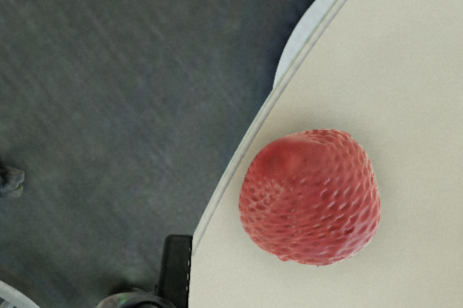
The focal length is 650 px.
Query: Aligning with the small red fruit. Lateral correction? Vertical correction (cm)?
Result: right 0.5 / up 0.9
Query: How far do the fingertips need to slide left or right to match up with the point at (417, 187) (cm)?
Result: right 4.4
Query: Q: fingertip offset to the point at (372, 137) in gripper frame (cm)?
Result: right 2.6 / up 1.5 / forward 7.2
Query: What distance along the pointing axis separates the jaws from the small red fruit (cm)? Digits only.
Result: 2.3
